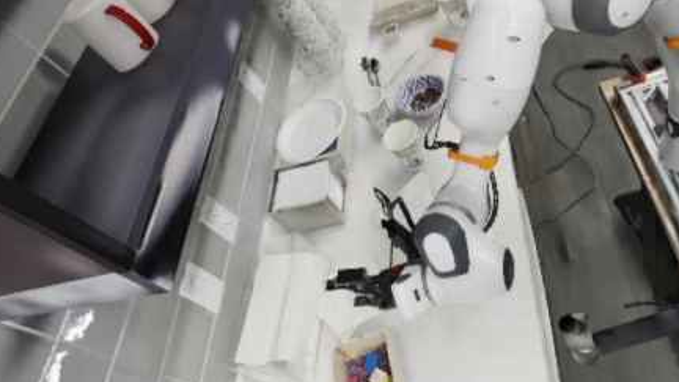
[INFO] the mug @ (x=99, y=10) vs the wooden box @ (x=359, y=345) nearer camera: the mug
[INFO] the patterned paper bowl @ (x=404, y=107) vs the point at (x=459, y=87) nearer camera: the point at (x=459, y=87)
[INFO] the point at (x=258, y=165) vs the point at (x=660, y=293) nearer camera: the point at (x=258, y=165)
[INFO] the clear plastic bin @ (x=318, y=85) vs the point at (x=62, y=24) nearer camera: the point at (x=62, y=24)
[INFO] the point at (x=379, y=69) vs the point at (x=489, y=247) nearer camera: the point at (x=489, y=247)
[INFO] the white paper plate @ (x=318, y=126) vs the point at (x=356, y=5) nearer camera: the white paper plate @ (x=318, y=126)
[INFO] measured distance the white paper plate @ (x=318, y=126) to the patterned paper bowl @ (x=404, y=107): 0.24 m
